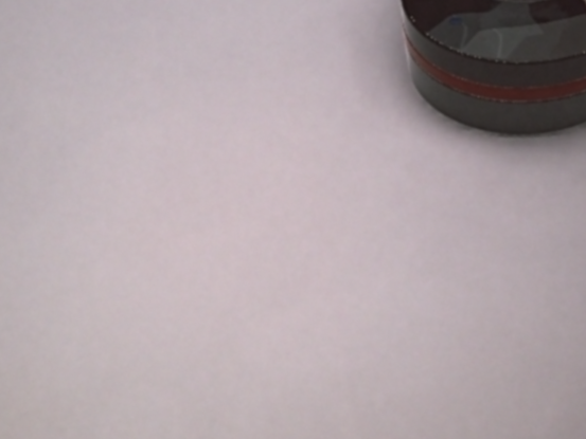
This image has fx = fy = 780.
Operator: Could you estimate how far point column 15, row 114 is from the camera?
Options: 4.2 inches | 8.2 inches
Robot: 8.2 inches
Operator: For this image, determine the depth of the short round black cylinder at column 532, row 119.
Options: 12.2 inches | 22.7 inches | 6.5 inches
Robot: 6.5 inches
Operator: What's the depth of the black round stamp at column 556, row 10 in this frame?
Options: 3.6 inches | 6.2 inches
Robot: 6.2 inches
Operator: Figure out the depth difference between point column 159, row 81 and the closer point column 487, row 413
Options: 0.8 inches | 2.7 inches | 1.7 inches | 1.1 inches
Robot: 2.7 inches
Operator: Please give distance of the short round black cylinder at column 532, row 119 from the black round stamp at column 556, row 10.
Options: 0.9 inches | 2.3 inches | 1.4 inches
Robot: 0.9 inches
